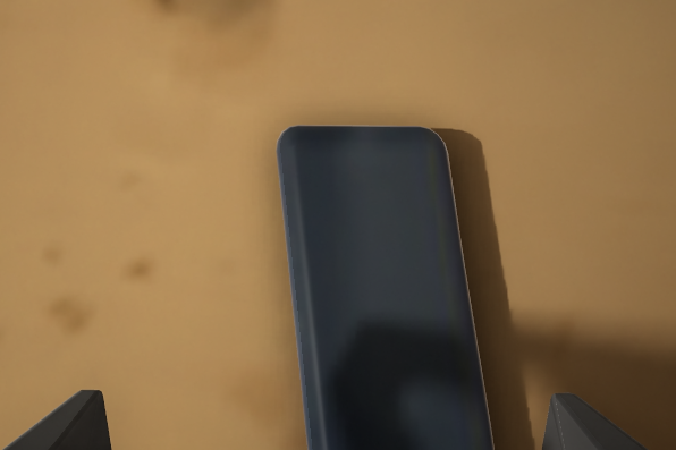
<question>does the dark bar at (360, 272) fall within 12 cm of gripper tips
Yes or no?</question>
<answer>yes</answer>
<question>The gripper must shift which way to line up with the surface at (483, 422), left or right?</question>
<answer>Confirmed: right.</answer>
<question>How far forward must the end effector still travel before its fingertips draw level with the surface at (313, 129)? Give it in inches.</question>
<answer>That'd be 2.8 in.</answer>
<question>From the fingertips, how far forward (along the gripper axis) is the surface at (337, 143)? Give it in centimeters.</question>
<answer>About 6.8 cm.</answer>
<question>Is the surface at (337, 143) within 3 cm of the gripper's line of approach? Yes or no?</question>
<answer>yes</answer>
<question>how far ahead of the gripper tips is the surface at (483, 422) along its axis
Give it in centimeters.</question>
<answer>Roughly 3.4 cm.</answer>
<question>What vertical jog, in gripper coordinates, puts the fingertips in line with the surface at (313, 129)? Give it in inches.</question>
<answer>It's 0.5 in up.</answer>
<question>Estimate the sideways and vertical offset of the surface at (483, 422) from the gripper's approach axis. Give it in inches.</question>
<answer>Move 1.2 in right and 1.2 in down.</answer>
